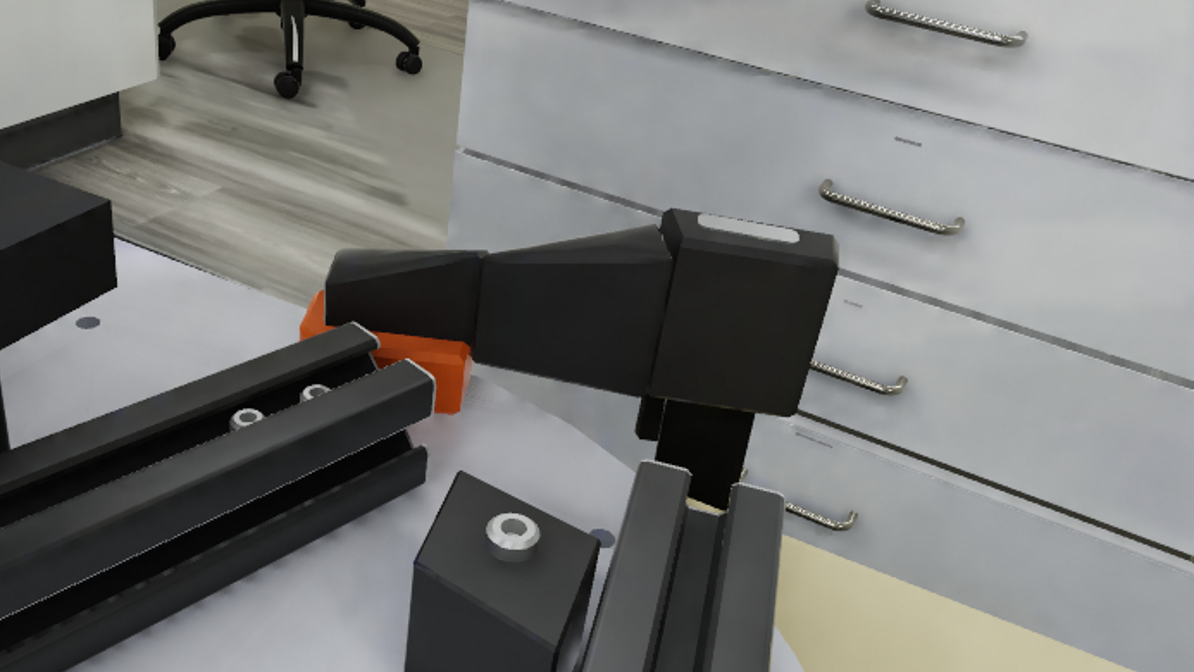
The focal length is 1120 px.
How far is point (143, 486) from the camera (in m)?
0.17
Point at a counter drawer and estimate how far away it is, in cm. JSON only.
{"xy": [1084, 271], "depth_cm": 80.1}
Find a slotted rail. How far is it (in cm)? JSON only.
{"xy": [152, 529], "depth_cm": 16.7}
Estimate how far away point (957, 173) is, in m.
0.81
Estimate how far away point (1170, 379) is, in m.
0.81
